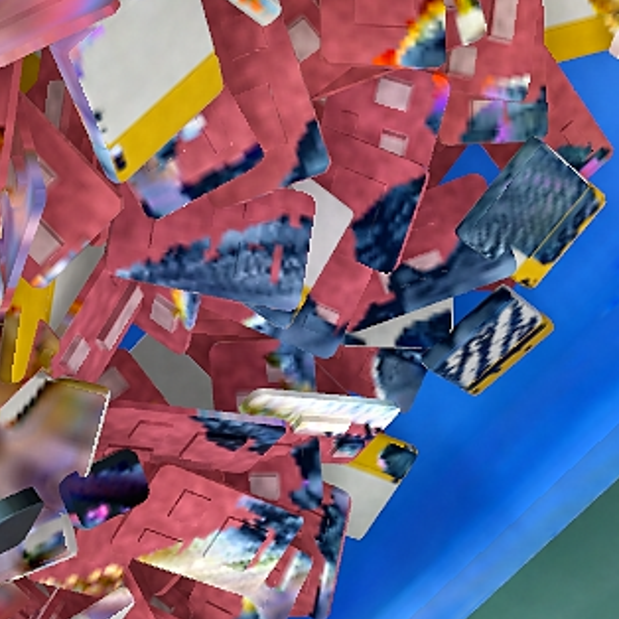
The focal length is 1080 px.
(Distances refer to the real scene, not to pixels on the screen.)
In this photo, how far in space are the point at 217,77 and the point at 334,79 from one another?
2.5 cm

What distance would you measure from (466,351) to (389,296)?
1.9 centimetres

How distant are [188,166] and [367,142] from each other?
0.036 meters

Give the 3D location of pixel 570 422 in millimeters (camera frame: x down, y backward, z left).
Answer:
(18, -179, -43)

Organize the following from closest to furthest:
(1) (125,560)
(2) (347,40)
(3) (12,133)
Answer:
(3) (12,133), (2) (347,40), (1) (125,560)

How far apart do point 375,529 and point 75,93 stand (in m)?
0.111

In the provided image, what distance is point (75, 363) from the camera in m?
0.143

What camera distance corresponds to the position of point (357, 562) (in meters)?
0.195

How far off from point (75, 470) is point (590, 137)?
97mm

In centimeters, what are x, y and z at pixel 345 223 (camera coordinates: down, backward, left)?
(-1.2, -15.7, -0.5)

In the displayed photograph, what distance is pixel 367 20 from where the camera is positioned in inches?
5.47

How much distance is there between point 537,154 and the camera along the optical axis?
15.8 centimetres

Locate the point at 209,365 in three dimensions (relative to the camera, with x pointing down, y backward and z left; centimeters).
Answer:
(0.9, -17.7, 1.6)

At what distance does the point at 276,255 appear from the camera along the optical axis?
14.9 centimetres

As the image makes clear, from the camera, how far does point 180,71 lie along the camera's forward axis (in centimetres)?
12.0

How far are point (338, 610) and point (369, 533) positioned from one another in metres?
0.014

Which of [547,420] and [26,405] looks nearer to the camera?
[26,405]

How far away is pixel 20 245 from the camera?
0.405 feet

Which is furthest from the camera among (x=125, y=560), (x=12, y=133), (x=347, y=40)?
(x=125, y=560)

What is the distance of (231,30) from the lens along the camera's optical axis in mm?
137

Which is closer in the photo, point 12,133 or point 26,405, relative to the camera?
point 12,133

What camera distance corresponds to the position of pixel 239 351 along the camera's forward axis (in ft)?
0.568
